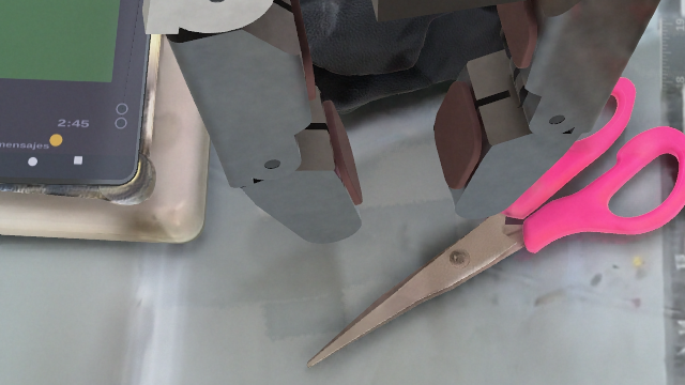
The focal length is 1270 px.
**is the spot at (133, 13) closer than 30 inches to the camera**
Yes.

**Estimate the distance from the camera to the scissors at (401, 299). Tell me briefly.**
Somewhere near 18.2 inches.

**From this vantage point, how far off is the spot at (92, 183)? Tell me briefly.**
Somewhere near 17.6 inches.

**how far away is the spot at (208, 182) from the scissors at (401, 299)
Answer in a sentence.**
The distance is about 3.3 inches.

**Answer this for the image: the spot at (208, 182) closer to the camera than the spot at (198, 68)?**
No.

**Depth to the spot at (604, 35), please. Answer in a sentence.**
The camera is 13.8 inches from the spot at (604, 35).

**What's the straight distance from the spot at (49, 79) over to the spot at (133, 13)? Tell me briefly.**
approx 1.6 inches

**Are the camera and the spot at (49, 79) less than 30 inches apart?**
Yes.

